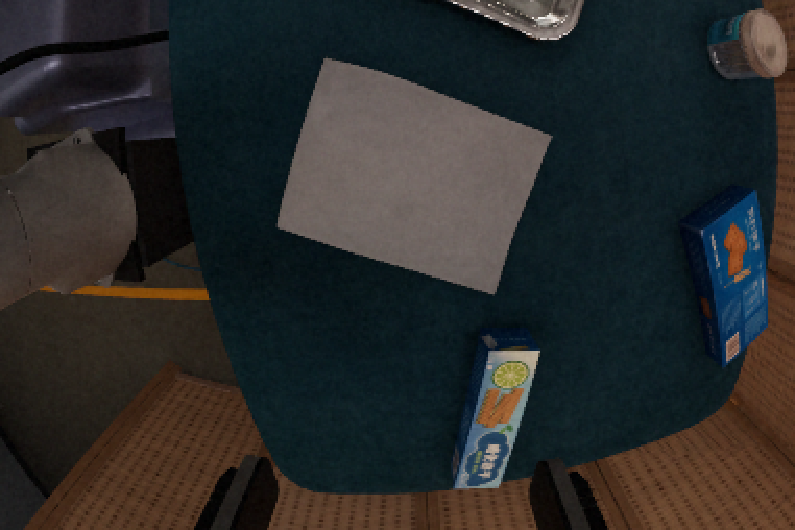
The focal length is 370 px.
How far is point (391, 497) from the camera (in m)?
0.764
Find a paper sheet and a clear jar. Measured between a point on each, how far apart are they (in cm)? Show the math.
Paper sheet: at (422, 174), depth ≈ 31.8 cm
Clear jar: at (733, 65), depth ≈ 26.6 cm
Difference in the image plane ≈ 34.9 cm
Depth difference = 31.8 - 26.6 = 5.2 cm
Total distance = √(difference in the image plane² + depth difference²) = √(34.9² + 5.2²) = 35.3 cm
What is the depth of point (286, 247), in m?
0.333
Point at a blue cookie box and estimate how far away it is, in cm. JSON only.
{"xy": [493, 359], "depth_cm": 30.9}
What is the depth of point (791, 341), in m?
0.528
